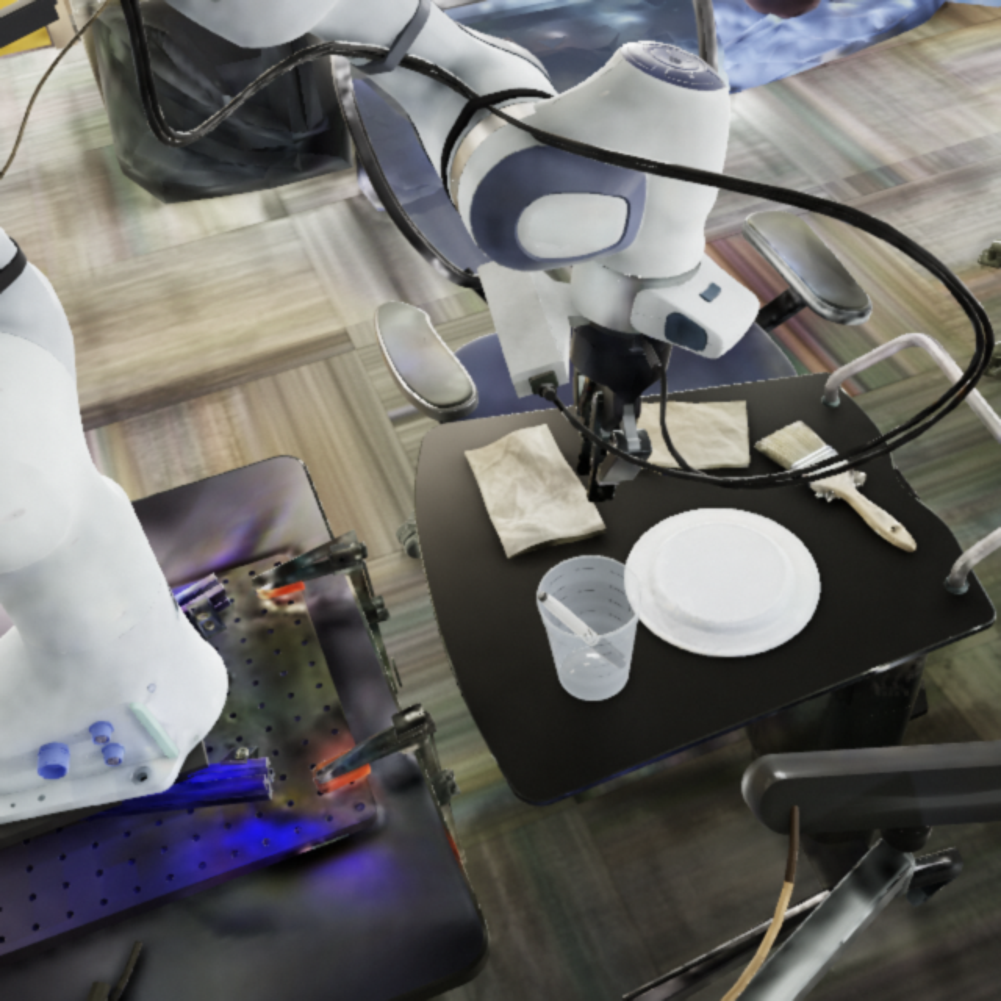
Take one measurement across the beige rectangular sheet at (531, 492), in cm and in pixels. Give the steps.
True size ≈ 10.4 cm
Endpoints: (488, 511), (575, 475)
Size in the image = sqrt((575 - 488)^2 + (511 - 475)^2) = 94 px
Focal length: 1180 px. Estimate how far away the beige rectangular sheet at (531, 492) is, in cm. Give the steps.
Distance = focal length * true size / size in the image = 1180 * 10.4 / 94 = 130.6 cm
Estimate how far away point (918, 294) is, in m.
2.567
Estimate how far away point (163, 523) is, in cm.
118.4
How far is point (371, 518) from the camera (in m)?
2.239
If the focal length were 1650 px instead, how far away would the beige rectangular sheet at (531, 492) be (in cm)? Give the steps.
Distance = focal length * true size / size in the image = 1650 * 10.4 / 94 = 182.6 cm
